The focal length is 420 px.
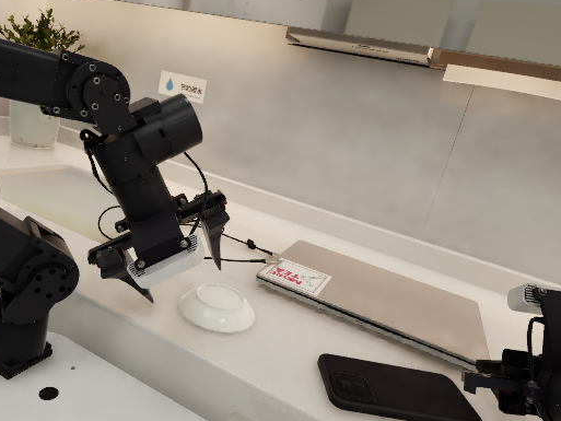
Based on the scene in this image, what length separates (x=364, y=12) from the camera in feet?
2.52

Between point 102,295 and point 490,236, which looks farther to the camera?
point 490,236

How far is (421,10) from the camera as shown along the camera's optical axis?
740 millimetres

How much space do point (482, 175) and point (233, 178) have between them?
0.55 metres

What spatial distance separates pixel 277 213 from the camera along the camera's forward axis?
3.404 feet

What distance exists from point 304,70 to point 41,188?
643 mm

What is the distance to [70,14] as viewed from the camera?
3.832 ft

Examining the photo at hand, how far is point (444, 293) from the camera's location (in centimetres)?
76.2

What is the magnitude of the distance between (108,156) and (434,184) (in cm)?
70.6

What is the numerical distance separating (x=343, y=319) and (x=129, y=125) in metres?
0.40

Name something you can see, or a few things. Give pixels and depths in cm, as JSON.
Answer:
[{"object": "black phone", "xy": [388, 390], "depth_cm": 47.3}, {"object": "closed laptop", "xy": [312, 270], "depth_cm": 70.7}, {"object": "small white dish", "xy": [202, 313], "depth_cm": 51.1}]

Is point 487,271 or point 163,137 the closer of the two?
point 163,137

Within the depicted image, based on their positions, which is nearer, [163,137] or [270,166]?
[163,137]

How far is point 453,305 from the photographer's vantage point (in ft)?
2.36

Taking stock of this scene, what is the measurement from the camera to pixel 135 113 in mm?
419

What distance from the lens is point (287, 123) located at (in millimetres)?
1006

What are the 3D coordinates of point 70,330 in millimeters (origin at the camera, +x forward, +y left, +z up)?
(520, 270, -155)

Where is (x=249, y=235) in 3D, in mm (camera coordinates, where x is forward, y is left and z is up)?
(866, 65, -51)
